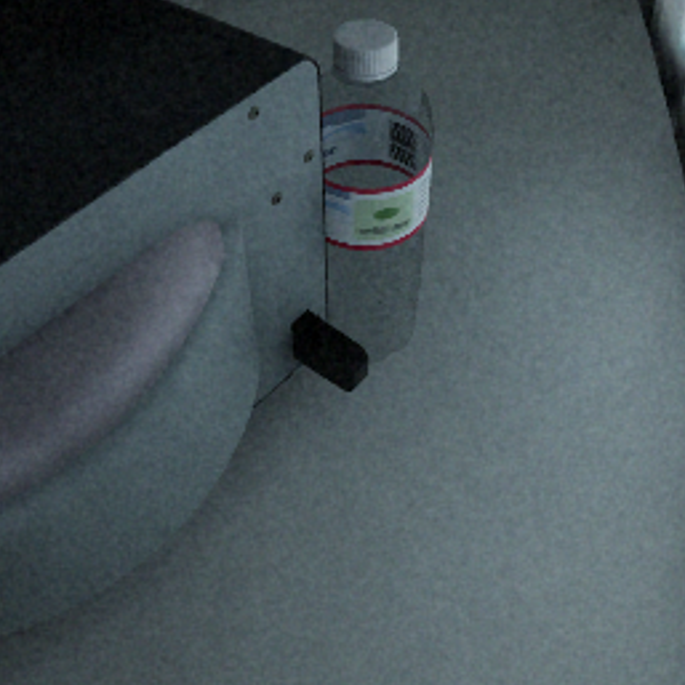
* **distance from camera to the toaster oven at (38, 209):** 0.23 m
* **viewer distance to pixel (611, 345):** 0.45 m
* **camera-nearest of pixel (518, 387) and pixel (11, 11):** pixel (11, 11)
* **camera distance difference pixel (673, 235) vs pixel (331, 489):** 0.11 m
